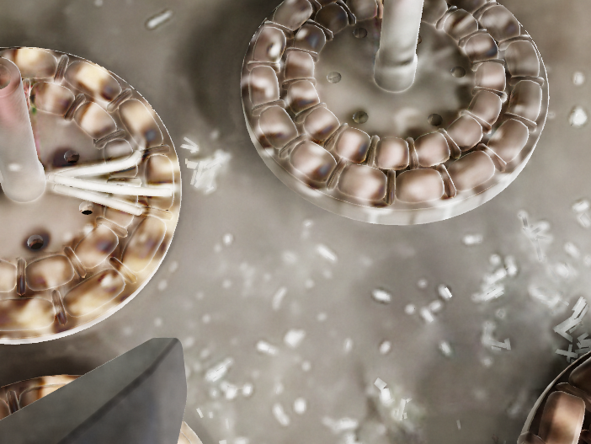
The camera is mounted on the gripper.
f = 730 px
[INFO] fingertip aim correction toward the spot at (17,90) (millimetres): left 122; up 18
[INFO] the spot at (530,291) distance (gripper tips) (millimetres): 248
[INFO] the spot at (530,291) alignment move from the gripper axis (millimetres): right 71; down 87
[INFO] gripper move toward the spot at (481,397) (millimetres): right 48; down 128; forward 197
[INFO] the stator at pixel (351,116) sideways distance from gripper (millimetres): left 13
